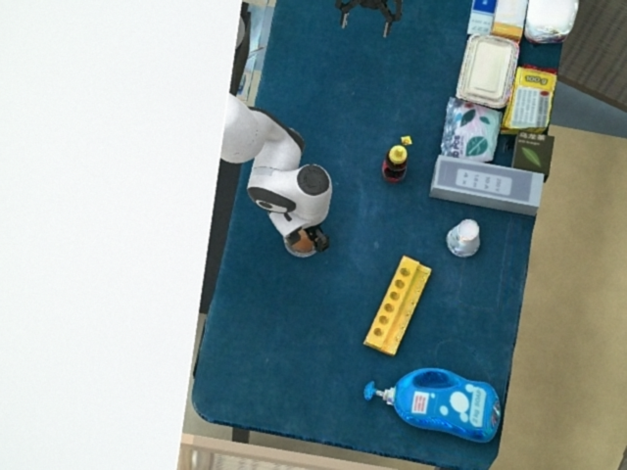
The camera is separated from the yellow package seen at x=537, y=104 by 463cm.
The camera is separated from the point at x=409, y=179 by 462cm.
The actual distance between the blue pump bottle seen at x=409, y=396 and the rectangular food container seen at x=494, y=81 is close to 80cm.
